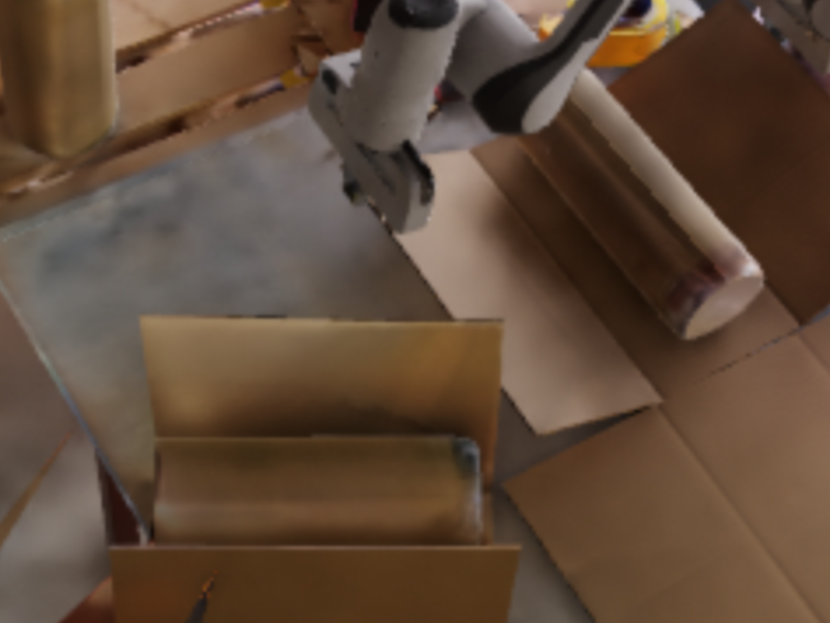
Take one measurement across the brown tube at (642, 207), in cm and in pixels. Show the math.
Physical size ≈ 11.9 cm
Opposite edges: (599, 244), (680, 175)
Apparent size = √((680 − 599)² + (244 − 175)²) = 106 px
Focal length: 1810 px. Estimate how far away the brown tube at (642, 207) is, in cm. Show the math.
Distance from the camera = focal length × physical size / apparent size = 1810 × 11.9 / 106 = 203.2 cm
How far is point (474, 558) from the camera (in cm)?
164.6
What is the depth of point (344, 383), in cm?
182.7
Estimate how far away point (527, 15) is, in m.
2.28
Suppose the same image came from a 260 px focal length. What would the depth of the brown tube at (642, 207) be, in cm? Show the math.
Distance from the camera = focal length × physical size / apparent size = 260 × 11.9 / 106 = 29.2 cm
